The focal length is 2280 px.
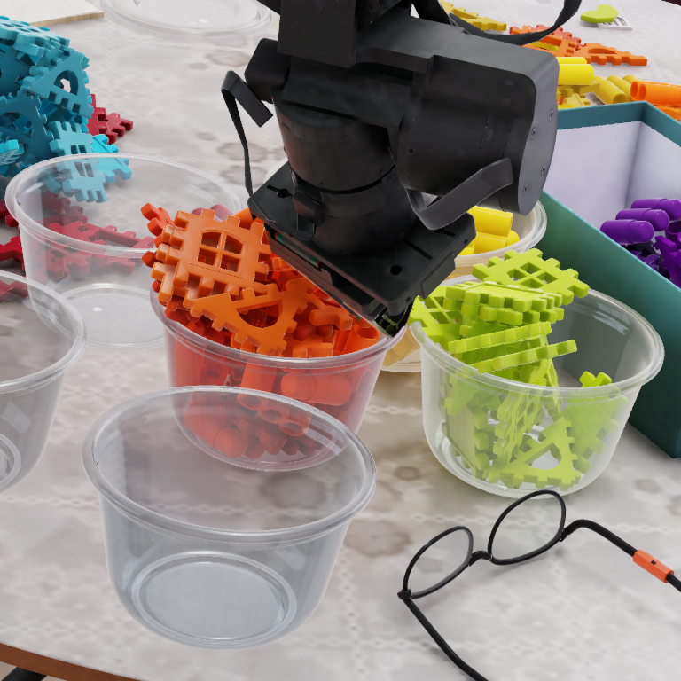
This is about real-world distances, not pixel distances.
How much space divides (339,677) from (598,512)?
0.759 feet

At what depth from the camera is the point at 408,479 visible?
4.182 ft

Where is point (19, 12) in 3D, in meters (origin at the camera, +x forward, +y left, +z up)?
(1.849, 0.260, 0.265)

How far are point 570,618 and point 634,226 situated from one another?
0.409 metres

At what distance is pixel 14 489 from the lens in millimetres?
1215

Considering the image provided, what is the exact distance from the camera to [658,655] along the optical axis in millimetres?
1149

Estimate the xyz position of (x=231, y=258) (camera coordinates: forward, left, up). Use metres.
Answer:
(1.220, 0.058, 0.044)

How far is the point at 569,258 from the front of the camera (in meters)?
1.393

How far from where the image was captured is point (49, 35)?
4.917ft

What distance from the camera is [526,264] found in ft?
4.336

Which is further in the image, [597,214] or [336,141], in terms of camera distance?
[597,214]

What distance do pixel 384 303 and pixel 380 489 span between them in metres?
0.187

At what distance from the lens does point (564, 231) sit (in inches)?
54.87

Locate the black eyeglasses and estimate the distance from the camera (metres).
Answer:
(432, 568), 1.152 metres

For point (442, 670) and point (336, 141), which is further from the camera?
point (442, 670)

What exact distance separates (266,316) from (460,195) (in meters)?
0.238

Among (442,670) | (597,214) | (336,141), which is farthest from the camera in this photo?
(597,214)

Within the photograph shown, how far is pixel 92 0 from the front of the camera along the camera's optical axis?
1913 mm
